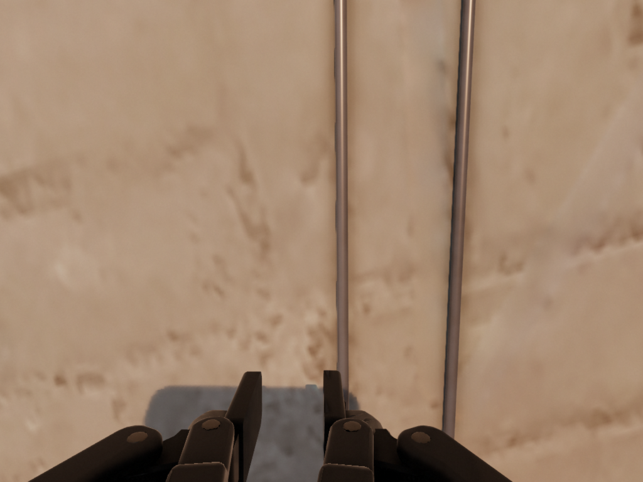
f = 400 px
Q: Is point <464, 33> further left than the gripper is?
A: No.
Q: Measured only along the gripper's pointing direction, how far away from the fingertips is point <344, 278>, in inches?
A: Approximately 2.6 inches.
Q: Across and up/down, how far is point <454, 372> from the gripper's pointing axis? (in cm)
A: 8.7 centimetres right / 2.1 centimetres down.
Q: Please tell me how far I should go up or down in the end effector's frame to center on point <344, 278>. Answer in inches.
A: 1.3 inches up.
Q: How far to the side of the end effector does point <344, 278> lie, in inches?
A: 1.0 inches right.
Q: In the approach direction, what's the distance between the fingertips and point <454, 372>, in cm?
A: Approximately 6.8 centimetres.
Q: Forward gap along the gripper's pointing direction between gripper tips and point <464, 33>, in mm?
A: Approximately 68 millimetres.
